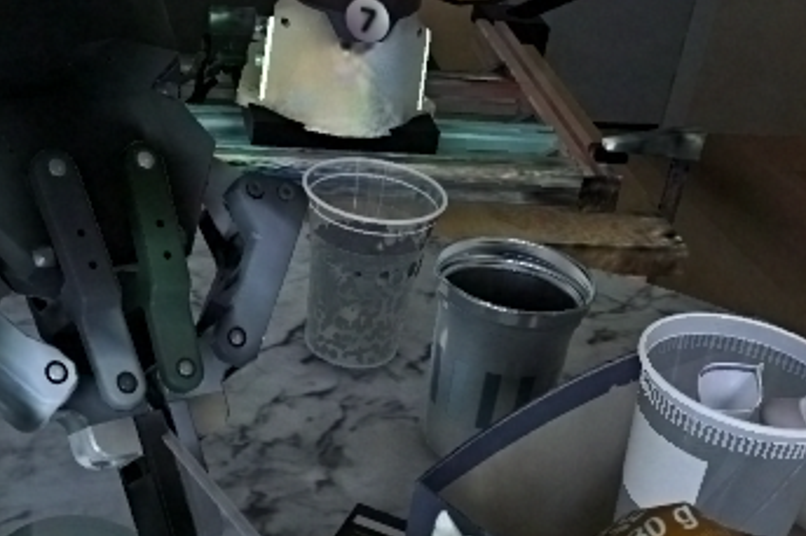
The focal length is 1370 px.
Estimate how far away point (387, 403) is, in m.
0.904
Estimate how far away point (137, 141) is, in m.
0.373
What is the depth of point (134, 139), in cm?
37.3
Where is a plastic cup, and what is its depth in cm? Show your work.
Position in the image: (333, 188)
Edges: (374, 159), (374, 367)
Size in the image = 367 − 159 = 208 px
Real size ≈ 14.3 cm
Depth = focal length × real size ÷ size in the image = 1370 × 14.3 ÷ 208 = 94.2 cm
